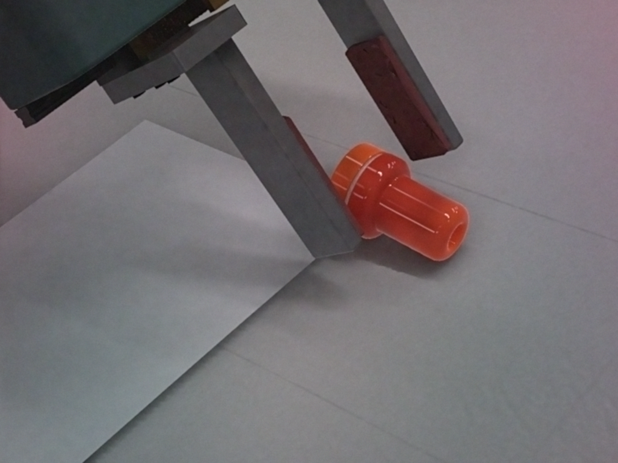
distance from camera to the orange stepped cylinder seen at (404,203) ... 36cm
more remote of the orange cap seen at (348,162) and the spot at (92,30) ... The orange cap seen at (348,162)
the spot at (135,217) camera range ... 40cm
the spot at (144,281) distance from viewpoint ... 38cm
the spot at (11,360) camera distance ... 36cm
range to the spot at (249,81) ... 33cm
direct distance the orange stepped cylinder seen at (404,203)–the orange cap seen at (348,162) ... 2cm
